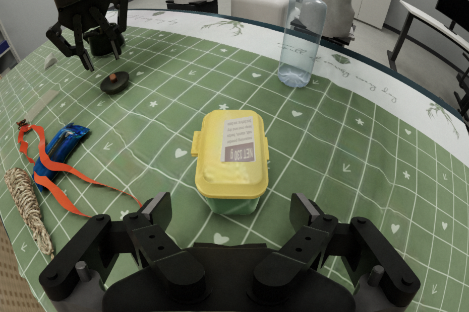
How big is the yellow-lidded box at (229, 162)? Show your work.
Physical size ≈ 10.0 cm
Endpoints: (229, 109), (229, 214)
Apparent size = 214 - 109 = 105 px
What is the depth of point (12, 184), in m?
0.187
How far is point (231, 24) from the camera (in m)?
0.488
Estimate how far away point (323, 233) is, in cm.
7.7
